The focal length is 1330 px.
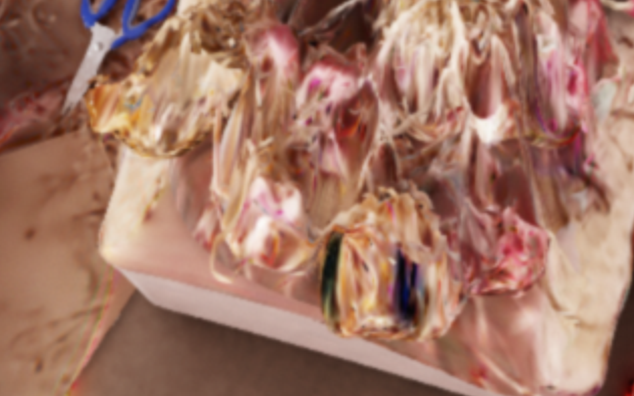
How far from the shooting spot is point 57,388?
55.33 inches

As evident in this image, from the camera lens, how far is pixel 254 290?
113.4 cm

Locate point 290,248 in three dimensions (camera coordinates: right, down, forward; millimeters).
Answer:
(-19, 37, 1001)

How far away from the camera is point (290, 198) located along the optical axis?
38.95 inches

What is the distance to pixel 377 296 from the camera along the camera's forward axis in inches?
39.28

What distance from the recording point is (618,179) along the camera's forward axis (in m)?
1.158

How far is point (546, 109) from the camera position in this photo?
1.123 meters

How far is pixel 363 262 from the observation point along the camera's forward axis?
99.4cm

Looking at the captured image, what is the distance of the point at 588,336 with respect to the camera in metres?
1.125

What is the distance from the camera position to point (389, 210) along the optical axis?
98.4 centimetres
